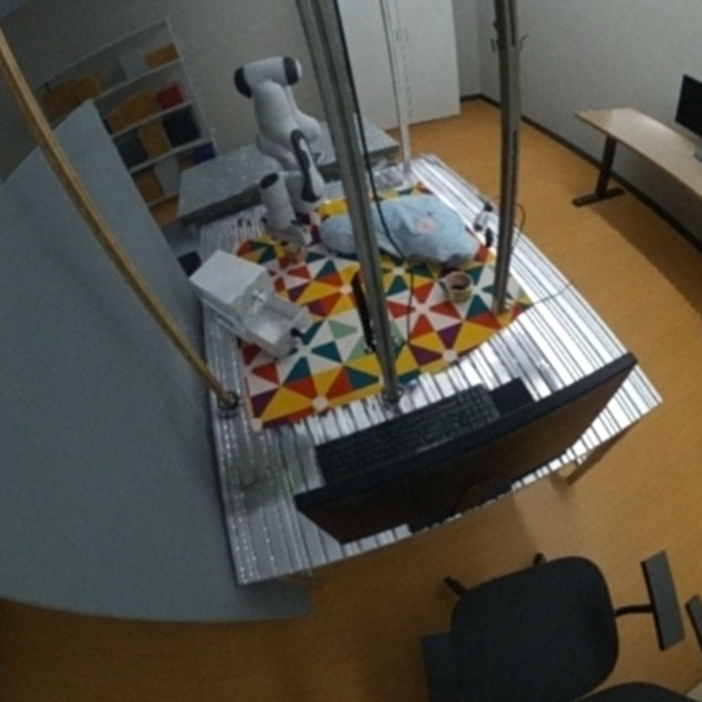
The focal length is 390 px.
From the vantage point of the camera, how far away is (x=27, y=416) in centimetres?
38.3

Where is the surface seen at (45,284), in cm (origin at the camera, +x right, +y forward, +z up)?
(-49.9, 49.7, 10.3)

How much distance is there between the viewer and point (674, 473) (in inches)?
53.02

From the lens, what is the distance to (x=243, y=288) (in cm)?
108.2

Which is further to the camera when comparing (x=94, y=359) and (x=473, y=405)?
(x=473, y=405)

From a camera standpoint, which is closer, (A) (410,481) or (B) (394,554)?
(A) (410,481)

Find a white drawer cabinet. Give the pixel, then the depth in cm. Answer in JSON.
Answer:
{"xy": [224, 271], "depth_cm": 114.4}

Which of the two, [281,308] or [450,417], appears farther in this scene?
[281,308]

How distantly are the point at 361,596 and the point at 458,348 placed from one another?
1053mm

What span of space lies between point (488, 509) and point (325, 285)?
1.120 meters

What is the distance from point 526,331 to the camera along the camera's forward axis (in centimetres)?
108.7

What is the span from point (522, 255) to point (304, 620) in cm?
161.8

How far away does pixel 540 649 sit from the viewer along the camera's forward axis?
2.542ft

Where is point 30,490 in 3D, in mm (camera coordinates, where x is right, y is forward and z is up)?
(-383, 342, -177)

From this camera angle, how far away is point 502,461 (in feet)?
1.913

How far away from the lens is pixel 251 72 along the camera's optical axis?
0.959 m

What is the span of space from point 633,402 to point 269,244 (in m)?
1.395

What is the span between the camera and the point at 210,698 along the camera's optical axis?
1114mm
